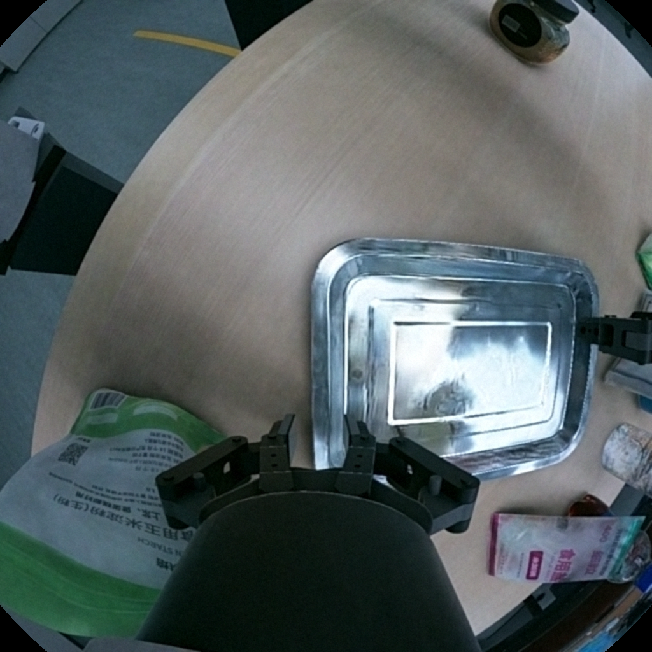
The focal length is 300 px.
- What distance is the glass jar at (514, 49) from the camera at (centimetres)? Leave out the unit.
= 17.7
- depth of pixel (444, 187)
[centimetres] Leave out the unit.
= 19.9
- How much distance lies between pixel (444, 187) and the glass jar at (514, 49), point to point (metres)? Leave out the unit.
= 0.239
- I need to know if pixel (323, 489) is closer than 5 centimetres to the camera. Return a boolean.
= false
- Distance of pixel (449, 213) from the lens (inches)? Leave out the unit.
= 7.9
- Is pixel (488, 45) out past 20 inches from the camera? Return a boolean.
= false
